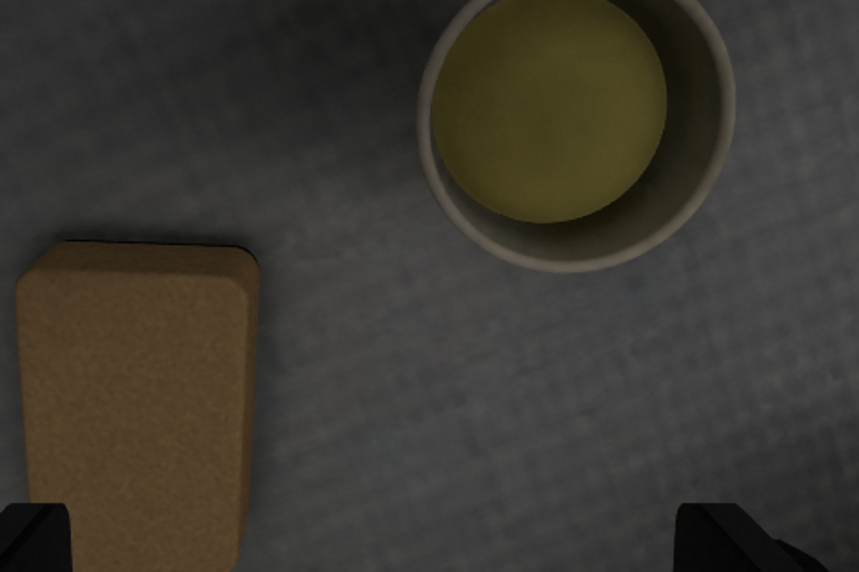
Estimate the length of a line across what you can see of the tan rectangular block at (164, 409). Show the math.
Actual size ≈ 7.2 cm
Edge pixels: (21, 409), (253, 409)
Apparent size = 253 - 21 = 232 px
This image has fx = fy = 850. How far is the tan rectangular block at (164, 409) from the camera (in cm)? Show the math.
Distance from the camera = focal length × actual size / apparent size = 850 × 7.2 / 232 = 26.4 cm
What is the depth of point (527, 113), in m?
0.194
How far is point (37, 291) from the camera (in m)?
0.252
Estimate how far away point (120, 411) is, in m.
0.263
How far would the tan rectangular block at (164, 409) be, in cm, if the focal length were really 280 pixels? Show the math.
Distance from the camera = focal length × actual size / apparent size = 280 × 7.2 / 232 = 8.7 cm
